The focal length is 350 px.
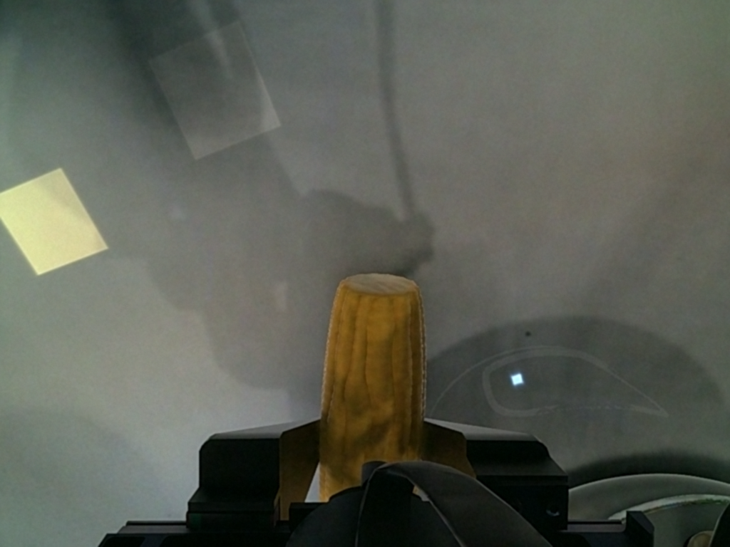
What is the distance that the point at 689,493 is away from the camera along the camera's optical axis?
0.660 feet

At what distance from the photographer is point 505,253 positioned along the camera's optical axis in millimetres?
197

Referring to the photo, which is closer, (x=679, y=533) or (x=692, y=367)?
(x=679, y=533)

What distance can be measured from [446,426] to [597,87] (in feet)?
0.57

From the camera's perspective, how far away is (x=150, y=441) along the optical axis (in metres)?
0.24

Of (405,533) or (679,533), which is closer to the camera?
(405,533)

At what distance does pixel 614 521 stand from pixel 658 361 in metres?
0.14

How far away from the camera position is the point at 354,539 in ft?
0.28

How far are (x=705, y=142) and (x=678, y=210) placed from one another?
0.114 ft

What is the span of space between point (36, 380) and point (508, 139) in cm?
31.7

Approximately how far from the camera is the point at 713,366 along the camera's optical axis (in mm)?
217

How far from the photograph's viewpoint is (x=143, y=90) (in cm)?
17.5

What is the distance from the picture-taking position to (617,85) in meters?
0.17

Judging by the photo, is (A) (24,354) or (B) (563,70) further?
(A) (24,354)

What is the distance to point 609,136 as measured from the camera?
0.18m

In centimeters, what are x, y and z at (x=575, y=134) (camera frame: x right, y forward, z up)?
(10.6, 17.9, 7.0)

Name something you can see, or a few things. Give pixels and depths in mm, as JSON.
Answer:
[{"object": "yellow corn", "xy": [367, 389], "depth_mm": 152}]

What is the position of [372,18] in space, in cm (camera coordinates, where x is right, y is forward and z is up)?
(0.3, 16.5, 11.9)
